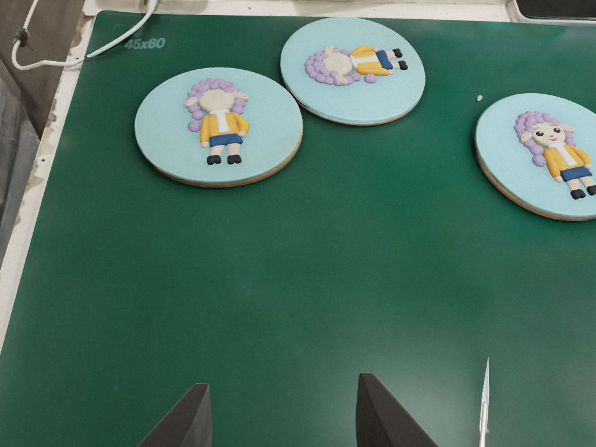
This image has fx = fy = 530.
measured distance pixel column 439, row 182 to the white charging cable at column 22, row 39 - 0.336m
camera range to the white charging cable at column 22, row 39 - 0.409m
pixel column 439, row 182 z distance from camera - 0.310m
